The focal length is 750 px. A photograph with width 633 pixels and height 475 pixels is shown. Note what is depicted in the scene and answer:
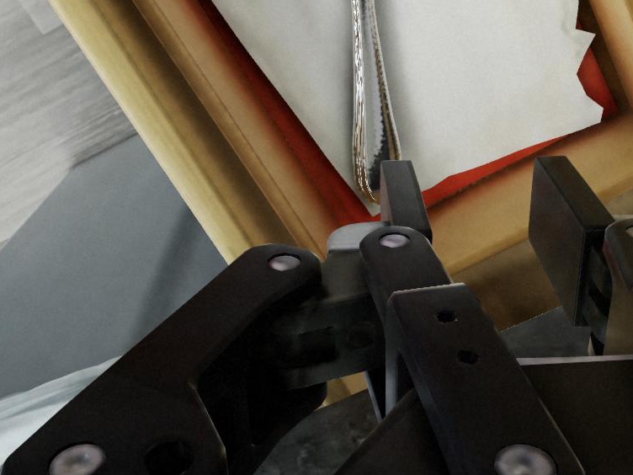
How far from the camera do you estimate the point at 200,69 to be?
266 mm

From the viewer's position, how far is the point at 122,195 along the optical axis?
2.744 feet

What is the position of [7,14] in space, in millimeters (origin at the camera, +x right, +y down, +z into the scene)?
(-410, -297, 1021)

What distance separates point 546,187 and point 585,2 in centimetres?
18.3

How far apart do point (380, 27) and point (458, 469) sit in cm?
25.4

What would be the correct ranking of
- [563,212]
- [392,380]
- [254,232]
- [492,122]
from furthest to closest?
1. [492,122]
2. [254,232]
3. [563,212]
4. [392,380]

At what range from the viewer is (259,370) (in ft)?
0.42

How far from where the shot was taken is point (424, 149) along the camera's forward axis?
331mm

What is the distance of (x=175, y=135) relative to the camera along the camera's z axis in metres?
0.26

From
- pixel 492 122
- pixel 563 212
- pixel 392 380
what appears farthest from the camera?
pixel 492 122

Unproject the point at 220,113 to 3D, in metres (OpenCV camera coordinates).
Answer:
(-0.035, -0.045, 0.273)

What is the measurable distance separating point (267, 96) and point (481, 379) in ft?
0.83

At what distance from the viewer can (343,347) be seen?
0.12m

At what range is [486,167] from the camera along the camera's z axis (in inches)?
13.31

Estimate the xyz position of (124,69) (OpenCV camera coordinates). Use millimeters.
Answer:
(-63, -55, 250)

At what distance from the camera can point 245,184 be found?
0.31m

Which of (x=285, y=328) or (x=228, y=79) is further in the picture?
(x=228, y=79)

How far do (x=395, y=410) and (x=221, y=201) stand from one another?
7.35 inches

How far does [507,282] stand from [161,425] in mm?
312

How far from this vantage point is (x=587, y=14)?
1.003 ft

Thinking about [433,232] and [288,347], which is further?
[433,232]

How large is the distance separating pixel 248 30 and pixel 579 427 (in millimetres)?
245

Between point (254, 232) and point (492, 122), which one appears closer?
point (254, 232)
